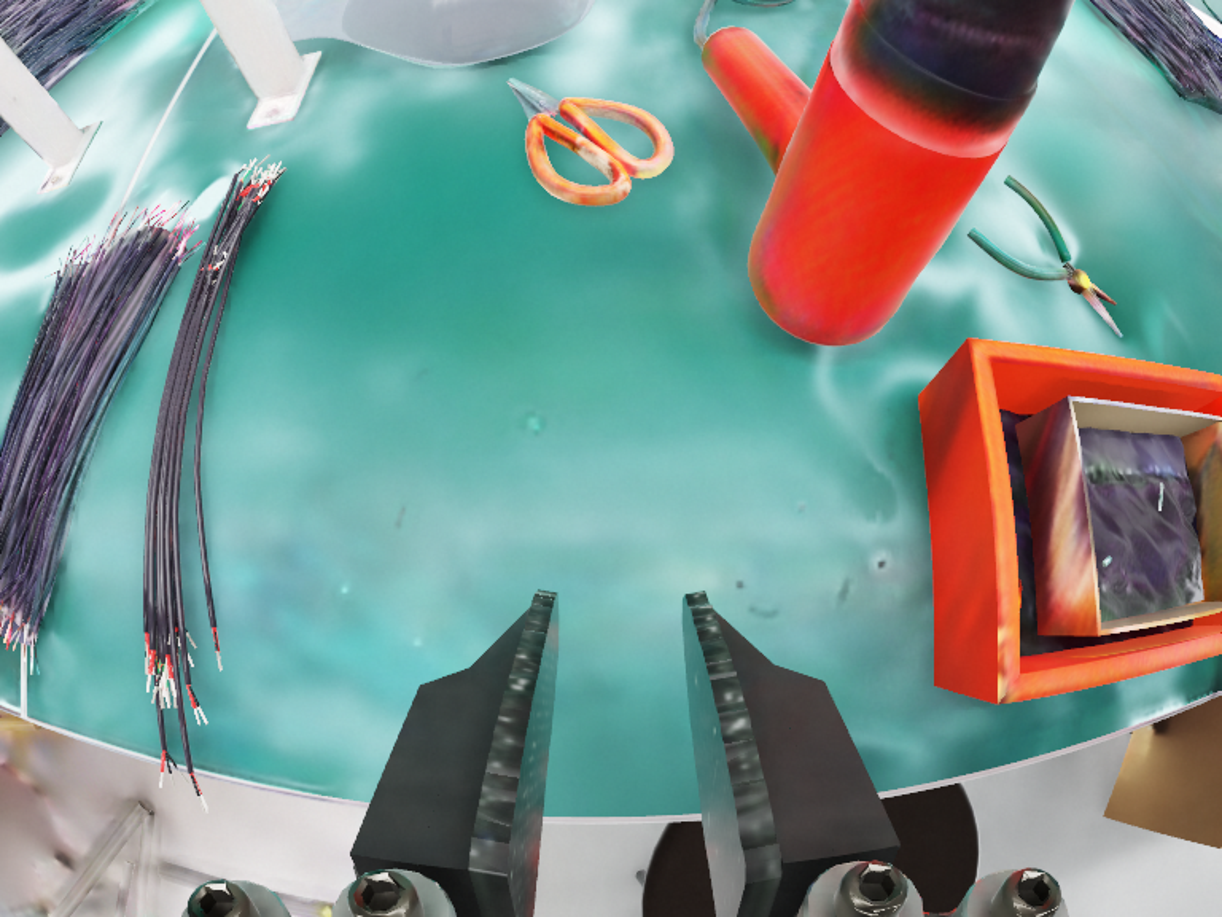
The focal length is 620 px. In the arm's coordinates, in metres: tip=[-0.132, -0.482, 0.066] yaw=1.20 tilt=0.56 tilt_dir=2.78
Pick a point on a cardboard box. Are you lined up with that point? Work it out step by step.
Cardboard box: at (1047, 444)
Going straight down, the gripper lands at: (616, 620)
Error right in the picture ≈ 0.176 m
Error up in the picture ≈ 0.058 m
Picture right, in the arm's axes = (cos(yaw), sin(yaw)) = (cos(1.20), sin(1.20)) = (0.362, 0.932)
Picture up, in the arm's axes = (-sin(yaw), cos(yaw)) = (-0.932, 0.362)
Move = error right × picture right + error up × picture up = 0.176 × (0.362, 0.932) + 0.058 × (-0.932, 0.362) = (0.010, 0.185) m
Target = tip + move = (-0.132, -0.482) + (0.010, 0.185) = (-0.122, -0.297) m
Distance to move = √(0.010² + 0.185²) = 0.185 m
Lined up (within 0.02 m)? 0.185 ≥ 0.02, so no
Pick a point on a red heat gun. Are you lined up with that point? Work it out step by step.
Red heat gun: at (842, 202)
Going straight down, the gripper lands at: (616, 620)
Error right in the picture ≈ 0.072 m
Error up in the picture ≈ 0.124 m
Picture right, in the arm's axes = (cos(yaw), sin(yaw)) = (cos(1.20), sin(1.20)) = (0.362, 0.932)
Picture up, in the arm's axes = (-sin(yaw), cos(yaw)) = (-0.932, 0.362)
Move = error right × picture right + error up × picture up = 0.072 × (0.362, 0.932) + 0.124 × (-0.932, 0.362) = (-0.090, 0.112) m
Target = tip + move = (-0.132, -0.482) + (-0.090, 0.112) = (-0.222, -0.370) m
Distance to move = √((-0.090)² + 0.112²) = 0.144 m
Lined up (within 0.02 m)? 0.144 ≥ 0.02, so no
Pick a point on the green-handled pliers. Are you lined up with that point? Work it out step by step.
Green-handled pliers: at (1035, 273)
Going straight down, the gripper lands at: (616, 620)
Error right in the picture ≈ 0.224 m
Error up in the picture ≈ 0.163 m
Picture right, in the arm's axes = (cos(yaw), sin(yaw)) = (cos(1.20), sin(1.20)) = (0.362, 0.932)
Picture up, in the arm's axes = (-sin(yaw), cos(yaw)) = (-0.932, 0.362)
Move = error right × picture right + error up × picture up = 0.224 × (0.362, 0.932) + 0.163 × (-0.932, 0.362) = (-0.071, 0.268) m
Target = tip + move = (-0.132, -0.482) + (-0.071, 0.268) = (-0.203, -0.214) m
Distance to move = √((-0.071)² + 0.268²) = 0.277 m
Lined up (within 0.02 m)? 0.277 ≥ 0.02, so no
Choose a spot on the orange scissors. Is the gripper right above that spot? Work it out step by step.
Orange scissors: at (599, 153)
Going straight down, the gripper lands at: (616, 620)
Error right in the picture ≈ -0.008 m
Error up in the picture ≈ 0.216 m
Picture right, in the arm's axes = (cos(yaw), sin(yaw)) = (cos(1.20), sin(1.20)) = (0.362, 0.932)
Picture up, in the arm's axes = (-sin(yaw), cos(yaw)) = (-0.932, 0.362)
Move = error right × picture right + error up × picture up = -0.008 × (0.362, 0.932) + 0.216 × (-0.932, 0.362) = (-0.204, 0.071) m
Target = tip + move = (-0.132, -0.482) + (-0.204, 0.071) = (-0.336, -0.411) m
Distance to move = √((-0.204)² + 0.071²) = 0.216 m
Lined up (within 0.02 m)? 0.216 ≥ 0.02, so no
